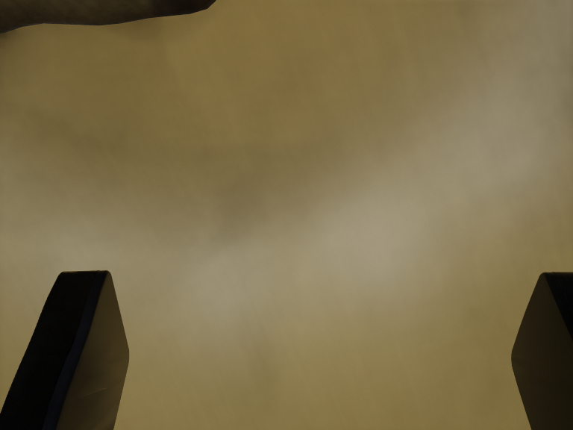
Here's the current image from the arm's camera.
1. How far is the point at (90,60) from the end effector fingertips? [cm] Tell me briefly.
From the end effector fingertips to the point at (90,60) it is 16.5 cm.
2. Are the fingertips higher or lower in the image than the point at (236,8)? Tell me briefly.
In the image, the fingertips appear lower than the point at (236,8).
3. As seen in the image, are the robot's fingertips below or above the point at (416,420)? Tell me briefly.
The robot's fingertips appear above the point at (416,420) in the image.
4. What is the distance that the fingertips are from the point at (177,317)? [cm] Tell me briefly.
From the end effector fingertips to the point at (177,317) it is 16.8 cm.
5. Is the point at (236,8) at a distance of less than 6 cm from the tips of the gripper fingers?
no
